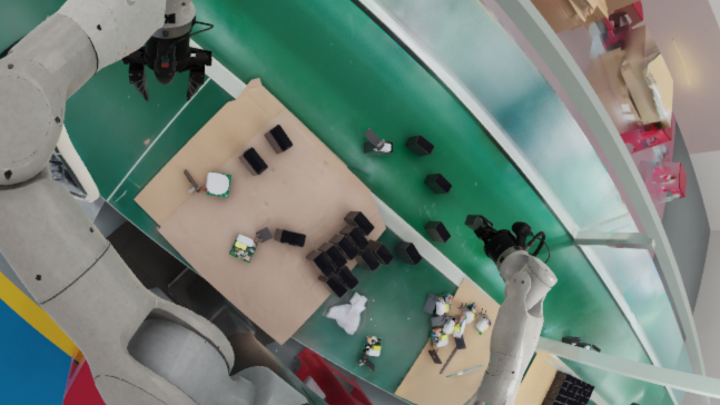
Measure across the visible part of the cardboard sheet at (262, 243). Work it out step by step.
True size ≈ 40.6 cm
Edge pixels: (217, 290), (343, 163)
Apparent size = √((343 - 217)² + (290 - 163)²) = 179 px
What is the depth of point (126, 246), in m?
1.347
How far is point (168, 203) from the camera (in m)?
0.776
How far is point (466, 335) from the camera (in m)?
0.999
